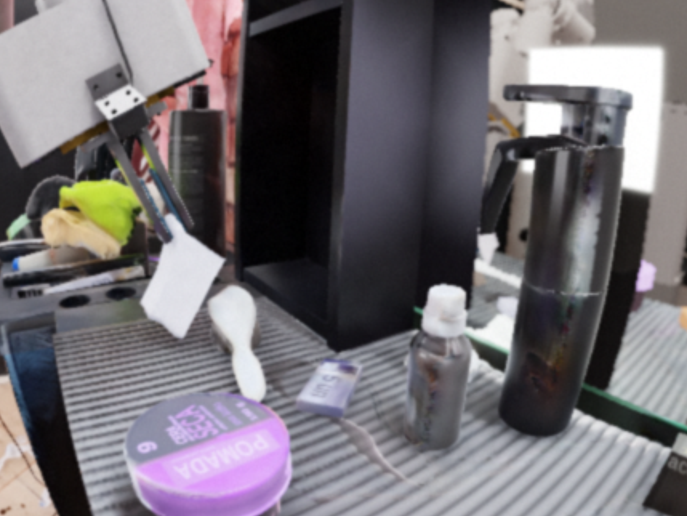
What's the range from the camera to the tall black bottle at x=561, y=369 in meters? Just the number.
0.237
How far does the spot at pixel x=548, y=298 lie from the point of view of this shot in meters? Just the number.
0.232
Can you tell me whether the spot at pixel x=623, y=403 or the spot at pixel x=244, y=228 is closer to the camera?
spot at pixel x=623, y=403
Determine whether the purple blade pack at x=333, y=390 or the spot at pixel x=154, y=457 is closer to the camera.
spot at pixel x=154, y=457
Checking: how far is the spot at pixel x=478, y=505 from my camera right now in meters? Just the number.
0.207
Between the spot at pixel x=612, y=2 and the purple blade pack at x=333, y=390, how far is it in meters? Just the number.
0.309
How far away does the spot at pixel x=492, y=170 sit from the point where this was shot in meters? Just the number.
0.268
